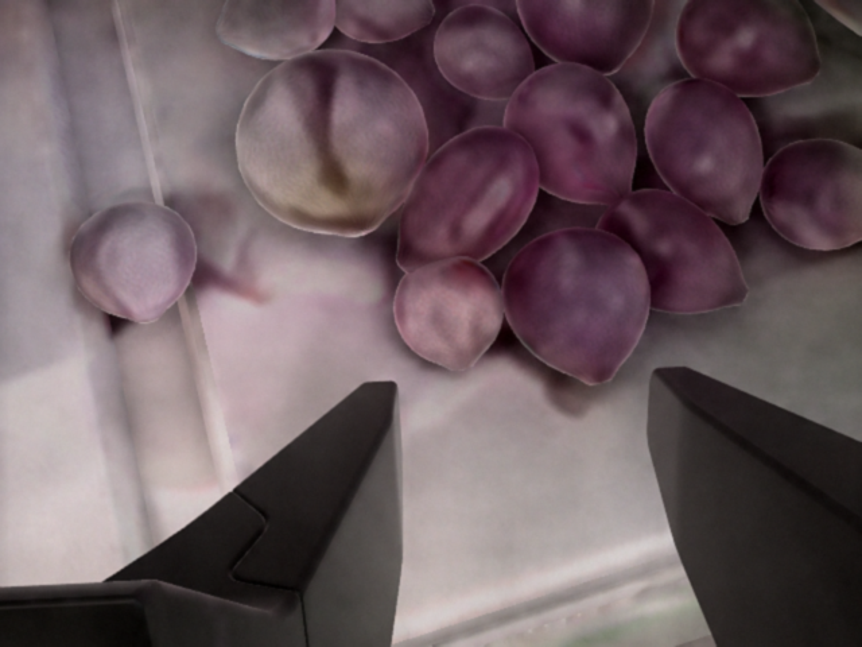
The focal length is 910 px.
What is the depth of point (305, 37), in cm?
18.2
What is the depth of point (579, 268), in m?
0.154
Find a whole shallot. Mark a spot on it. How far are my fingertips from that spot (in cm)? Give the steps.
Where the fingertips would meet: at (523, 415), depth ≈ 11.2 cm
Whole shallot: at (459, 298), depth ≈ 15.8 cm
Forward = object depth - fingertip depth = 15.8 - 11.2 = 4.6 cm
Right of the fingertips ≈ -0.6 cm
Down from the fingertips ≈ -1.6 cm
Total distance = √(forward² + right² + down²) = √(4.6² + (-0.6)² + (-1.6)²) = 4.9 cm
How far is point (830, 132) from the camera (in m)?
0.189
